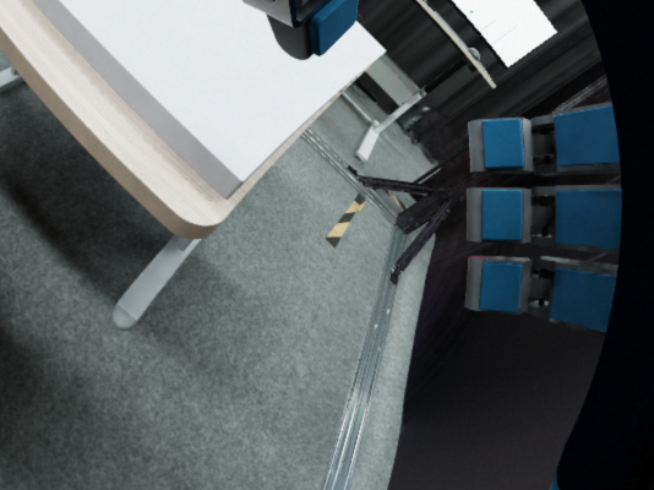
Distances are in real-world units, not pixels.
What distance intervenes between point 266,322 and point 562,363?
0.824 m

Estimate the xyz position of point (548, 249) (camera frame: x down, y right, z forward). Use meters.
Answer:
(0.021, 0.830, 1.151)

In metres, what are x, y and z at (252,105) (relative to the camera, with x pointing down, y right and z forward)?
(-0.091, -0.050, 0.218)

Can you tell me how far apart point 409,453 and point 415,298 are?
2.220 feet

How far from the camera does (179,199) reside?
172mm

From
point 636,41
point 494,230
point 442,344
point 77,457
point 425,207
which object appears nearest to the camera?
point 636,41

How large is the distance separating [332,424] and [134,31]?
3.154ft

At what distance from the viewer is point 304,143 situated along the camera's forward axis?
1.439m

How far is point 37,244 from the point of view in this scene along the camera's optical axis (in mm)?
588

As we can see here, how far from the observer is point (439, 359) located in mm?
1149

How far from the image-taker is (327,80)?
0.317 meters

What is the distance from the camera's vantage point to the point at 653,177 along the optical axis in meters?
0.017

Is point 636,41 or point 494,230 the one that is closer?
point 636,41

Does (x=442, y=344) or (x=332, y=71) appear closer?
(x=332, y=71)

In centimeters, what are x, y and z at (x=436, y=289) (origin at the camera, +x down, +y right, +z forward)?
(19.5, 47.2, 146.8)

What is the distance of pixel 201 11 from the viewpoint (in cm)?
23.0

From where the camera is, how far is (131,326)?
0.657m

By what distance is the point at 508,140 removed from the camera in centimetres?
13.5

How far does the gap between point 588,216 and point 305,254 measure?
1.049 meters

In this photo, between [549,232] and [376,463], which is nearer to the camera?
[376,463]

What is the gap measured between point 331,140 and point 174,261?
104.4 centimetres

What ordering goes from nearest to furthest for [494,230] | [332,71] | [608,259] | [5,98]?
[494,230], [332,71], [5,98], [608,259]

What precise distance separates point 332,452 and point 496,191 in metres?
0.908
